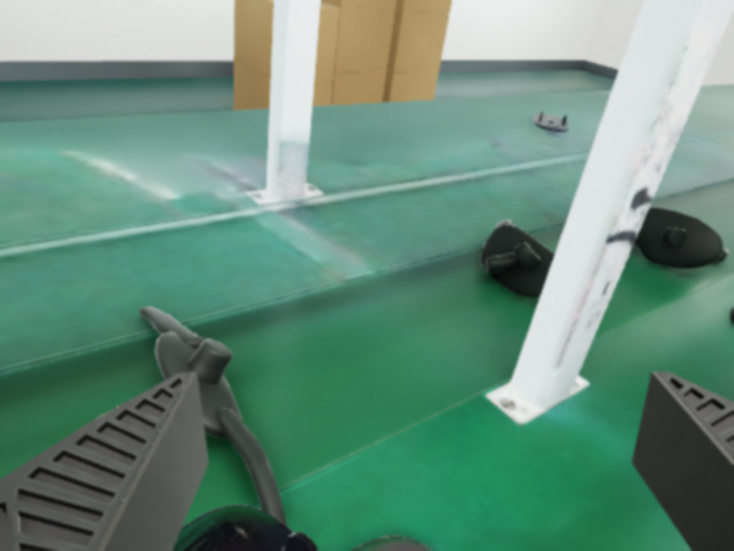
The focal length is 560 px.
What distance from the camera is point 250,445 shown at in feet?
1.30

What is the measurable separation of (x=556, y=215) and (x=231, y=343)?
0.59m

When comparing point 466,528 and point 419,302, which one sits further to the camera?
point 419,302

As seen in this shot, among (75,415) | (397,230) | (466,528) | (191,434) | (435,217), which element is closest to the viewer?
(191,434)

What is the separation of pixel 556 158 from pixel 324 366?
2.740 feet

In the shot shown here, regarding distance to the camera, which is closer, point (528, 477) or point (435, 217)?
point (528, 477)

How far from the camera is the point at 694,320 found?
0.67m

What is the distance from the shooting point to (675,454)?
12.3cm

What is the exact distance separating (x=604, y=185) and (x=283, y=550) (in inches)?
12.56

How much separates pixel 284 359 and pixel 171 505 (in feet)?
1.34

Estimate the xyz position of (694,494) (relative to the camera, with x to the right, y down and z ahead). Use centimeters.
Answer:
(6.8, 4.5, 11.6)

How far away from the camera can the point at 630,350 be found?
0.60 meters

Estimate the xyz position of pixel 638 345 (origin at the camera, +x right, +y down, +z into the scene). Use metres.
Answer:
(0.297, 0.076, 0.612)

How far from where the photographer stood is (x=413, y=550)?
0.36m

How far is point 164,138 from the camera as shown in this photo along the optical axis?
0.96 metres

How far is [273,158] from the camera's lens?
0.79m

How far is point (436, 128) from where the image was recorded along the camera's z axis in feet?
4.04
